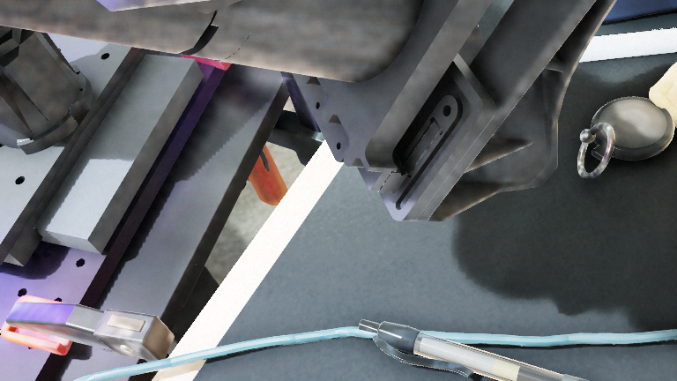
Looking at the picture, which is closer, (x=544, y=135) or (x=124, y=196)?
(x=544, y=135)

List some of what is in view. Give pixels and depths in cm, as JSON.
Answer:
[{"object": "blue cable", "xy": [167, 365], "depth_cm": 32.2}, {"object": "dark disc", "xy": [634, 132], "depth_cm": 33.9}, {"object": "pen", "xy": [497, 366], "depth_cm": 28.7}]

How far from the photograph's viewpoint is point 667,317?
11.57 inches

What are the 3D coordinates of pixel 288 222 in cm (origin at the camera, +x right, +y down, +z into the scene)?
(-2.6, 1.7, 36.9)

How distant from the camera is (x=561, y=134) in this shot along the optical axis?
0.36m

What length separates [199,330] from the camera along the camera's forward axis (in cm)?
34.3

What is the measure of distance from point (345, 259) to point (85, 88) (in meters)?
0.20

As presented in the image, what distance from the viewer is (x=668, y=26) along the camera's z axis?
36.2 cm

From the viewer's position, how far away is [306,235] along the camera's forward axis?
1.172ft

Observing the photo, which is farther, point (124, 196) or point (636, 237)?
point (124, 196)

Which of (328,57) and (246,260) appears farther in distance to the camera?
(246,260)

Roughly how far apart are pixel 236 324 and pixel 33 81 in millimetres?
181

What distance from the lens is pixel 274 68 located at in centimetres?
19.6

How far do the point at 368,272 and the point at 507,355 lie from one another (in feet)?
0.25

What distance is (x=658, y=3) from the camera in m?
0.36

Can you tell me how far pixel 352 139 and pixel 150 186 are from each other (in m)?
0.25

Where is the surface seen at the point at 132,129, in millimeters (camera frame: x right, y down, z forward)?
(-126, -38, 433)

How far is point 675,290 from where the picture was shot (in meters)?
0.30
